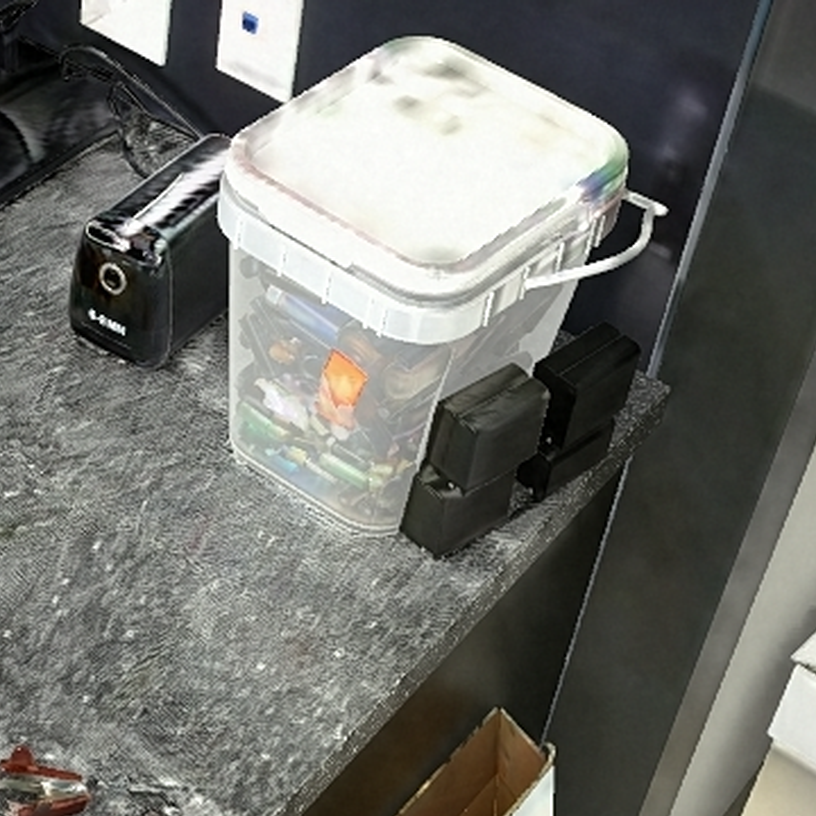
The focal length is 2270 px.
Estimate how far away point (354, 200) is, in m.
1.407
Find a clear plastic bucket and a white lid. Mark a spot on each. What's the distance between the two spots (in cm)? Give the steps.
Clear plastic bucket: at (386, 422), depth: about 145.5 cm
White lid: at (334, 171), depth: about 142.6 cm
Offset across the image: about 16.0 cm
Depth offset = 145.5 - 142.6 = 2.9 cm
Straight-line distance = sqrt(offset across the image^2 + depth offset^2) = sqrt(16.0^2 + 2.9^2) = 16.3 cm
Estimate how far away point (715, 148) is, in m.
1.532
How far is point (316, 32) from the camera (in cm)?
169.1
